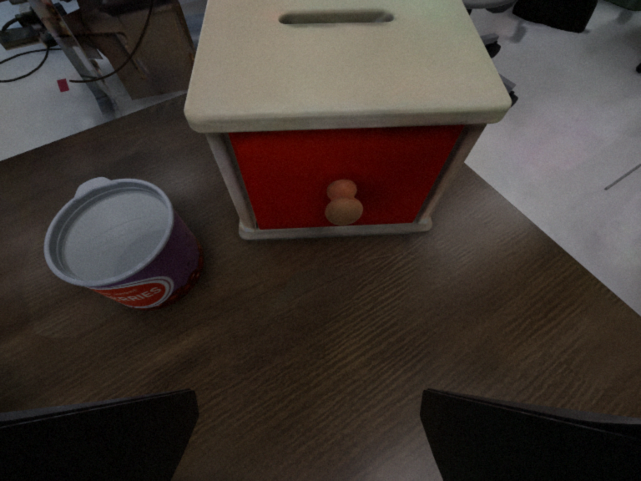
camera-to-purple container @ (170, 271) distance: 0.176 m
straight-line distance the surface at (7, 410) to the surface at (282, 184): 0.199 m
the surface at (159, 342) depth value: 0.188 m
camera range to the surface at (282, 184): 0.177 m
